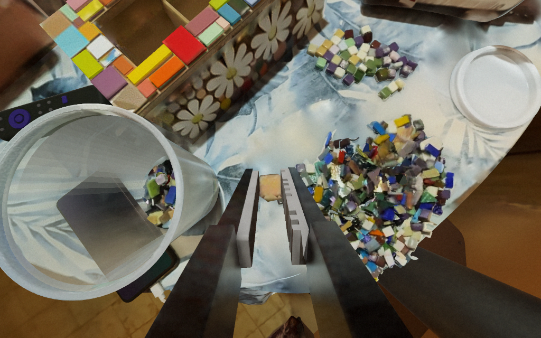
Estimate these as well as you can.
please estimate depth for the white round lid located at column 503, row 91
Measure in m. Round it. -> 0.22 m.
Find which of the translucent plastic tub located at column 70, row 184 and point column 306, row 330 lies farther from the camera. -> Point column 306, row 330.
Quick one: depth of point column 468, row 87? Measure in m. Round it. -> 0.22 m.
